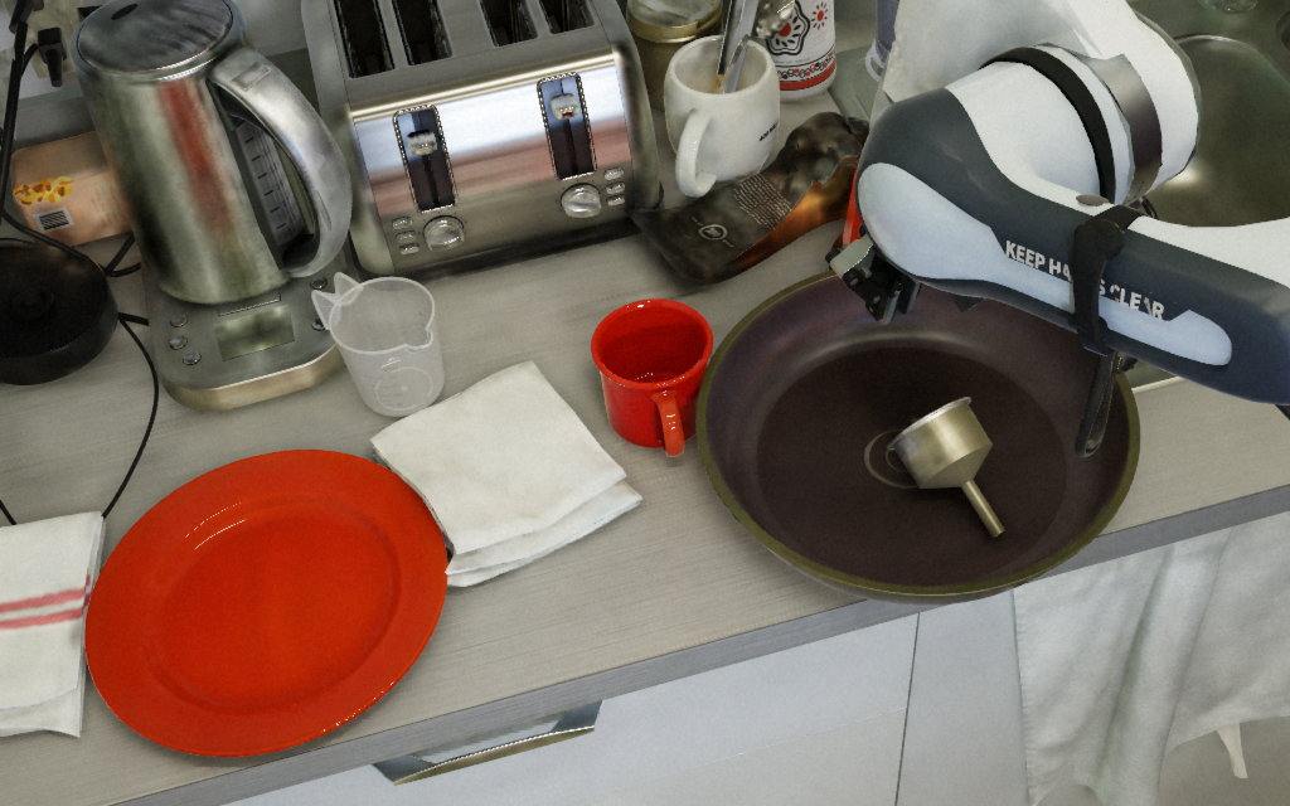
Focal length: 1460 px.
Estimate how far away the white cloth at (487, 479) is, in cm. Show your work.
True size ≈ 13.8 cm
Opposite edges: (430, 513), (584, 425)
Apparent size = √((584 − 430)² + (513 − 425)²) = 177 px
Depth = focal length × true size ÷ apparent size = 1460 × 13.8 ÷ 177 = 113.8 cm
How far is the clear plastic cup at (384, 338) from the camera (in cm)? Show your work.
True size ≈ 7.9 cm
Opposite edges: (344, 360), (434, 312)
Apparent size = √((434 − 344)² + (360 − 312)²) = 102 px
Depth = focal length × true size ÷ apparent size = 1460 × 7.9 ÷ 102 = 113.1 cm
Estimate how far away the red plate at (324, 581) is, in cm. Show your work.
True size ≈ 25.5 cm
Opposite edges: (97, 688), (434, 519)
Apparent size = √((434 − 97)² + (688 − 519)²) = 377 px
Depth = focal length × true size ÷ apparent size = 1460 × 25.5 ÷ 377 = 98.8 cm
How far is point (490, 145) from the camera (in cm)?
117.3
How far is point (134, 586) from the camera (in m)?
1.054
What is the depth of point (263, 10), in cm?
131.8
